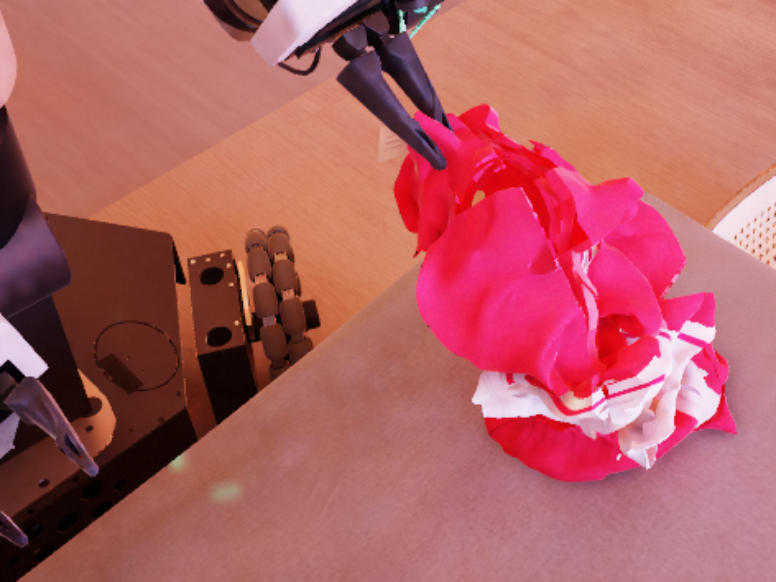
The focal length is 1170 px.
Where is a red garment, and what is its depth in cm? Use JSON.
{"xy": [563, 263], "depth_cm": 66.4}
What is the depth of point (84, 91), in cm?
171.5
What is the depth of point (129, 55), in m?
1.78
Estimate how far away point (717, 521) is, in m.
0.73
